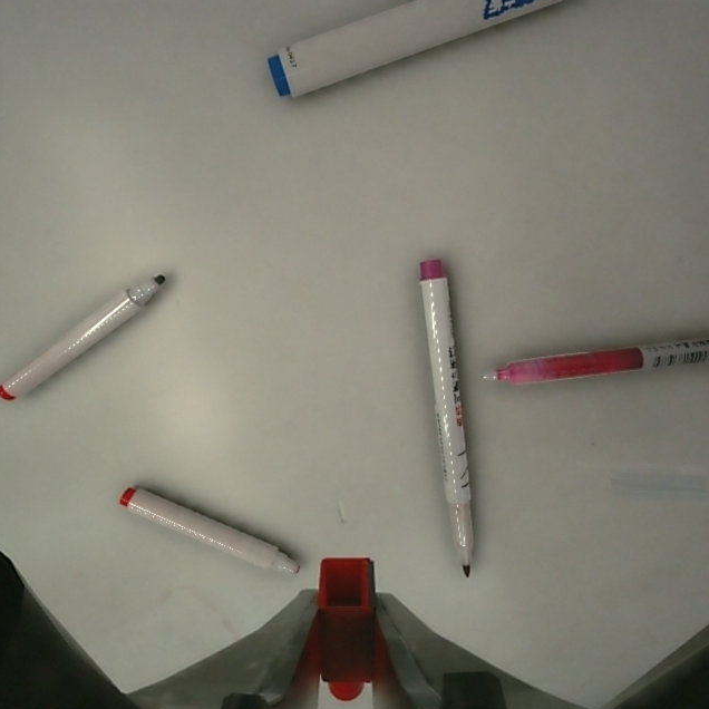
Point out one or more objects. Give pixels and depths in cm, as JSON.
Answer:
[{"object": "white pen", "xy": [453, 423], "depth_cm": 18.0}, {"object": "red pen cap", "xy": [345, 673], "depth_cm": 9.6}]

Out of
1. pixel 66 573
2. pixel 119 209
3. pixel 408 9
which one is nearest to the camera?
pixel 408 9

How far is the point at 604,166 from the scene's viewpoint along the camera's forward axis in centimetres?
17.7

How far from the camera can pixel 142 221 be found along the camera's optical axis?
182mm

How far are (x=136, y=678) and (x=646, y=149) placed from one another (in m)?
0.326

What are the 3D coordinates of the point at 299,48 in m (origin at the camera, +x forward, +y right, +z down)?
(0.158, -0.020, -0.110)

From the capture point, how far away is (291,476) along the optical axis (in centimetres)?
19.6

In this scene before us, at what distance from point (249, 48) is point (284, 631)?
0.196 m

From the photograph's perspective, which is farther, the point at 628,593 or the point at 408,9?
the point at 628,593

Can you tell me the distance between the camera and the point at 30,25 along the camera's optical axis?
173 millimetres

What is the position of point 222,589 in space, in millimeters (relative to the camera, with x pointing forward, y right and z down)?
(203, -61, 109)

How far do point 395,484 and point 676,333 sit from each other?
0.135 m

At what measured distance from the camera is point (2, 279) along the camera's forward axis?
18.6 cm

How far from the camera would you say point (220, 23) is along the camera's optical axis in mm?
172

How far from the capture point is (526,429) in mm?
192

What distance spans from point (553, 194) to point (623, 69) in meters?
0.053

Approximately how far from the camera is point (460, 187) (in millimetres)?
179

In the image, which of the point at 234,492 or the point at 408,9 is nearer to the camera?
the point at 408,9
